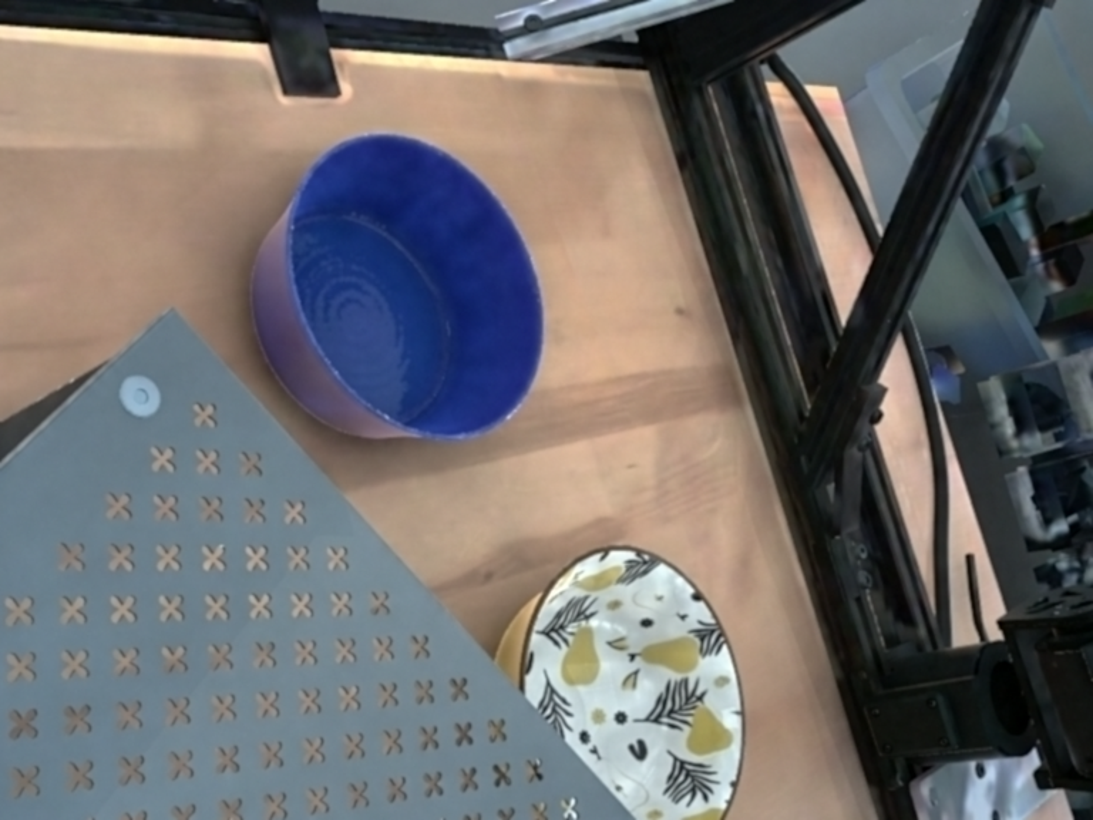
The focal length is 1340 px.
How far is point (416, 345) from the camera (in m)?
0.542
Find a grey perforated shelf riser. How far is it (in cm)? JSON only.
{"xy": [170, 358], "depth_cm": 31.1}
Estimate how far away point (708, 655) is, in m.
0.544
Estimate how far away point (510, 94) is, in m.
0.626
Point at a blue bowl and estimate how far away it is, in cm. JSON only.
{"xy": [394, 342], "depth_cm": 53.4}
